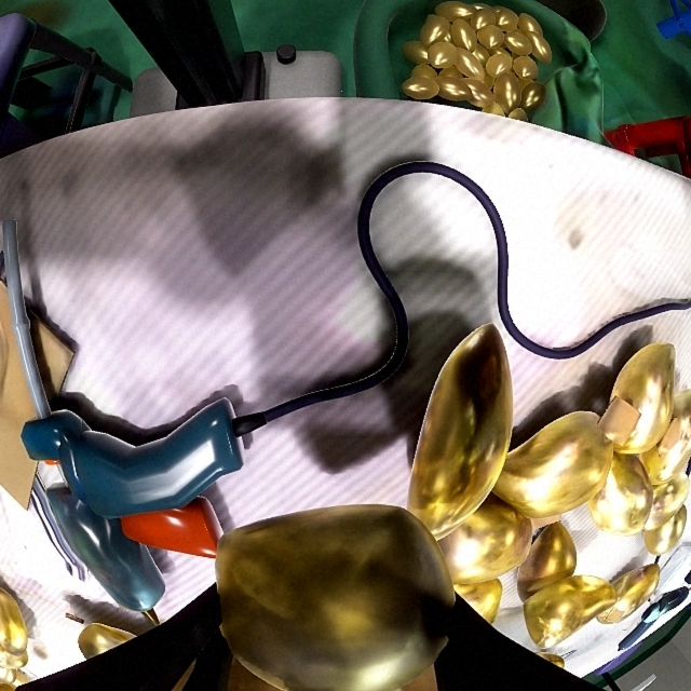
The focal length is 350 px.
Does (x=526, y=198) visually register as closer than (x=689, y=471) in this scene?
Yes

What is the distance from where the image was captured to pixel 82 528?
0.452 ft

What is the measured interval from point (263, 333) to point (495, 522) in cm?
15.7

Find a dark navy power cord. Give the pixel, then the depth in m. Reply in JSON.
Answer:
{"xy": [300, 404], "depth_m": 0.164}

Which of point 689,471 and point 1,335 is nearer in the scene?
point 1,335

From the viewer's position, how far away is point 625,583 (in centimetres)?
24.2

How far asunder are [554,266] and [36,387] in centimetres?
29.0

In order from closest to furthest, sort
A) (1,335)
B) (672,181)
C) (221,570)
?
(221,570) < (1,335) < (672,181)

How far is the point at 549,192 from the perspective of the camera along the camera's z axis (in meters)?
0.163

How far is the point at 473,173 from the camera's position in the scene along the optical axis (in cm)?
15.7

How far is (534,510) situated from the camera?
16.6 cm

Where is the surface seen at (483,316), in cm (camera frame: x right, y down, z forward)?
(7.1, -1.5, 17.4)

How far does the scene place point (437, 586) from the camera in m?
0.067

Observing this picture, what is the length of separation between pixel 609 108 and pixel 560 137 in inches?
51.34

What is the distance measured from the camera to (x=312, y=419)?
0.576 feet

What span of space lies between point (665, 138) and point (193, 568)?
121.0 cm

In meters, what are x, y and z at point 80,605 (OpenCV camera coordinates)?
(-0.241, 0.236, 0.195)

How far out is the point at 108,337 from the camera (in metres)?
0.154

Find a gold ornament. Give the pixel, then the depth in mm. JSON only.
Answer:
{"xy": [297, 598], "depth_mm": 66}
